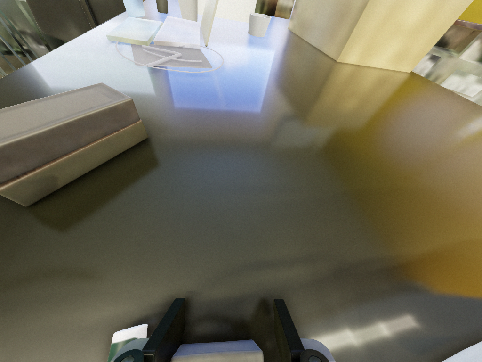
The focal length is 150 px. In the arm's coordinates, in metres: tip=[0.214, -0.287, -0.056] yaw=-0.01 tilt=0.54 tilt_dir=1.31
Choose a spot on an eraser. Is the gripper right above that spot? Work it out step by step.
Eraser: at (72, 122)
Spot straight below the gripper: (229, 308)
Gap right in the picture ≈ -0.142 m
Gap up in the picture ≈ 0.126 m
Picture right, in the arm's axes = (cos(yaw), sin(yaw)) = (cos(-0.01), sin(-0.01)) = (1.000, -0.010)
Picture up, in the arm's axes = (-sin(yaw), cos(yaw)) = (0.010, 1.000)
Move = gap right × picture right + gap up × picture up = -0.142 × (1.000, -0.010) + 0.126 × (0.010, 1.000) = (-0.141, 0.127) m
Target = tip + move = (0.214, -0.287) + (-0.141, 0.127) = (0.073, -0.160) m
Distance to move = √((-0.141)² + 0.127²) = 0.190 m
Lined up (within 0.02 m)? 0.190 ≥ 0.02, so no
